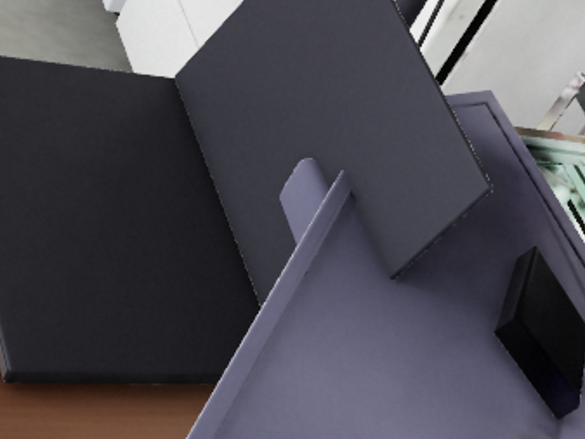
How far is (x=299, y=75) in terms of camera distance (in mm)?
1369

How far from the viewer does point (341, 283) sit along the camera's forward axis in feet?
3.92

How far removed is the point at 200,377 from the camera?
4.085 feet

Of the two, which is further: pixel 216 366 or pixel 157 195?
pixel 157 195

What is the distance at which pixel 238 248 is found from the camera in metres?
1.37

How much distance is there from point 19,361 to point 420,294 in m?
0.32

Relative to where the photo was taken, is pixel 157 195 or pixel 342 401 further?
pixel 157 195

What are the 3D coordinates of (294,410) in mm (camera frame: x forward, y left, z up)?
(1074, -1, -135)

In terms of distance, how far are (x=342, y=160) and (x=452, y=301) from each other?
0.519 ft

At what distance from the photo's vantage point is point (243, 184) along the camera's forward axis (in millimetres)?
1385

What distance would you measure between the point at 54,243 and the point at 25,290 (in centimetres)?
6.5

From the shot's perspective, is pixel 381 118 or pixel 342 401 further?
pixel 381 118

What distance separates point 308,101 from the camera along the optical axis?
135.1 cm

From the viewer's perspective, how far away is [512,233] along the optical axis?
4.418 feet

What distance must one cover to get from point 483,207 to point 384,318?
8.42 inches

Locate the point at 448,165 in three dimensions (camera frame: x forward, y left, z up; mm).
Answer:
(1210, -125, 43)

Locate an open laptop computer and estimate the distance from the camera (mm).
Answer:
(105, 222), 1316 mm

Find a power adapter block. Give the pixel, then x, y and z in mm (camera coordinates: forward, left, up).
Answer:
(559, 346), at (1212, -214, -102)

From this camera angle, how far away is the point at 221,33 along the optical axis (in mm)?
1467
